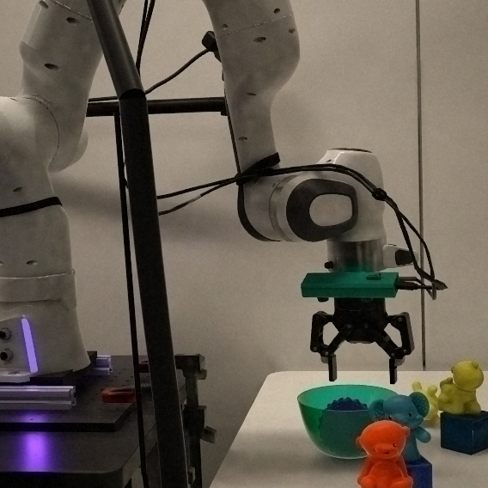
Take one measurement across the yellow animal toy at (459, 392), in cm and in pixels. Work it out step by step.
True span ≈ 8.1 cm
Edge pixels: (458, 414), (462, 361)
Apparent span = √((462 − 458)² + (414 − 361)²) = 53 px
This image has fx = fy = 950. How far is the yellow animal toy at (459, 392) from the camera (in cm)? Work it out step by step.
Distance from the camera = focal length × true span / apparent span = 950 × 8.1 / 53 = 145.2 cm
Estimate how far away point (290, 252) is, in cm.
193.8
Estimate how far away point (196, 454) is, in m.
1.447
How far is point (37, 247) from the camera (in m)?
1.315
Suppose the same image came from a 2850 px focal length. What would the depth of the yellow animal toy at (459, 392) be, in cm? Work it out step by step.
Distance from the camera = focal length × true span / apparent span = 2850 × 8.1 / 53 = 435.6 cm
